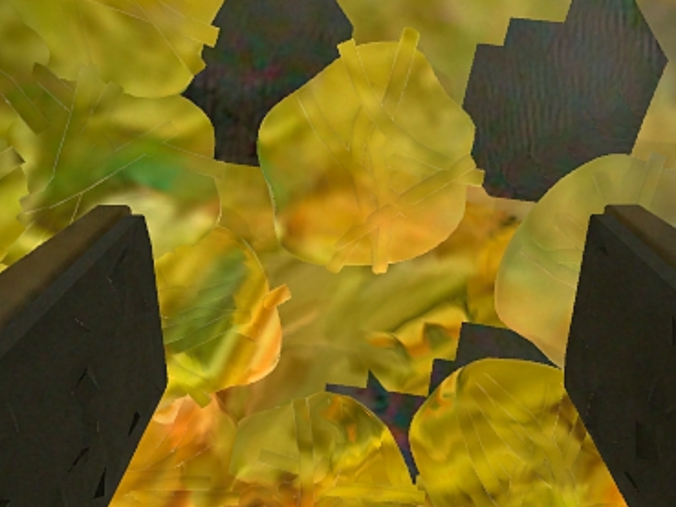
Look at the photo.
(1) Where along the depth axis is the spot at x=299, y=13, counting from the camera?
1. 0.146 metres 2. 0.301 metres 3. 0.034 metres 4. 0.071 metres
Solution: 1
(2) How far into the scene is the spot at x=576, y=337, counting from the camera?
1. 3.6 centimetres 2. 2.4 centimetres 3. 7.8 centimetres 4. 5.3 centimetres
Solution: 3
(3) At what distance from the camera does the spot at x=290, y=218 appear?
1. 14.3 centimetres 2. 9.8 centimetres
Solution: 1
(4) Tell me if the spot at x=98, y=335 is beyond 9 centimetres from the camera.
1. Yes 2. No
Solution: 2
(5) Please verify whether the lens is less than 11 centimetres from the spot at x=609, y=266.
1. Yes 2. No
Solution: 1
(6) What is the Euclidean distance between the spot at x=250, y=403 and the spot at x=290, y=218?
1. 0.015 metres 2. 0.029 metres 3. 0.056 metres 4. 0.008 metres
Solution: 3
